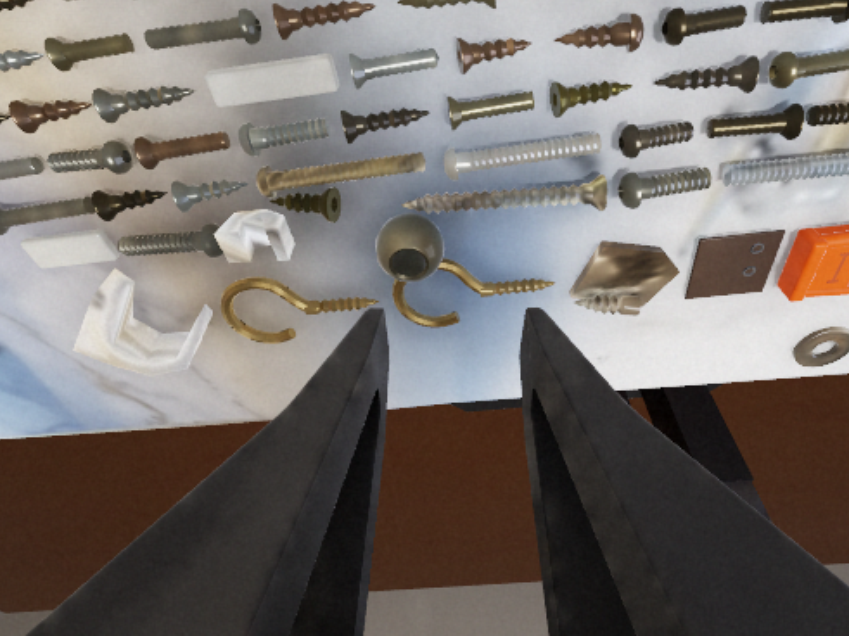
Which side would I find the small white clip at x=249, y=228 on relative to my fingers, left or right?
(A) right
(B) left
(B) left
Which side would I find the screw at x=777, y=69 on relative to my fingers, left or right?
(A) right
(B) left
(A) right
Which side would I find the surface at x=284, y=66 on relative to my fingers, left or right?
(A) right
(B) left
(B) left
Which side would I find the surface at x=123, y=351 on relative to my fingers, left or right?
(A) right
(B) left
(B) left
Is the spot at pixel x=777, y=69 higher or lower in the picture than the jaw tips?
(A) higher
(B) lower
(A) higher
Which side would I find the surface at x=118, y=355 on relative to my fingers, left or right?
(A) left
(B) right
(A) left
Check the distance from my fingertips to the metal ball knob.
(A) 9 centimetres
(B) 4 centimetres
(B) 4 centimetres
